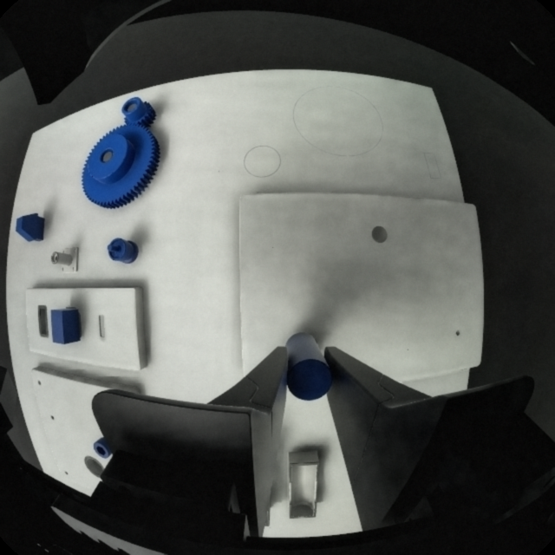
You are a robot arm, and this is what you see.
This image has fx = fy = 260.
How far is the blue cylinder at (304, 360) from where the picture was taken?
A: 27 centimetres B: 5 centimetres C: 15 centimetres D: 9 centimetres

D

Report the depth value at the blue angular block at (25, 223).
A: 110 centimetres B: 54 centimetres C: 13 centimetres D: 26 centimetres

C

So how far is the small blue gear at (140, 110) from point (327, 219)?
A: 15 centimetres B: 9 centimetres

A

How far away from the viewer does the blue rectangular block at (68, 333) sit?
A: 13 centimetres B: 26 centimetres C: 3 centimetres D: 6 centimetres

A

